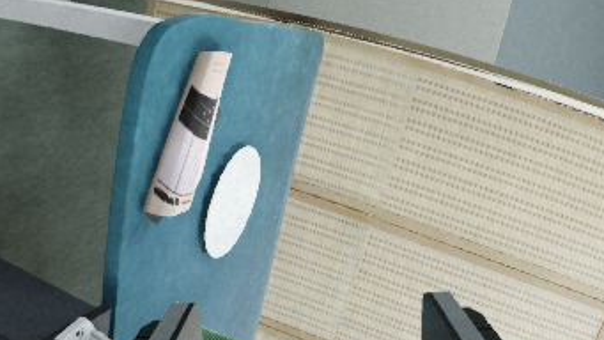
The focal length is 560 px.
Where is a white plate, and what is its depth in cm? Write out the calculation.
Position in the image: (236, 193)
Opposite edges: (214, 256), (250, 147)
Size in the image = √((250 − 214)² + (256 − 147)²) = 115 px
Actual size ≈ 20.1 cm
Distance from the camera = focal length × actual size / size in the image = 560 × 20.1 / 115 = 97.9 cm
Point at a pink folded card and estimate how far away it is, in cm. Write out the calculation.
Position in the image: (204, 108)
Opposite edges: (164, 215), (220, 51)
Size in the image = √((220 − 164)² + (215 − 51)²) = 173 px
Actual size ≈ 22.2 cm
Distance from the camera = focal length × actual size / size in the image = 560 × 22.2 / 173 = 71.9 cm
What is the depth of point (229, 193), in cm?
98.3
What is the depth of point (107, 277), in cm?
70.8
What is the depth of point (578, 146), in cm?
140.2
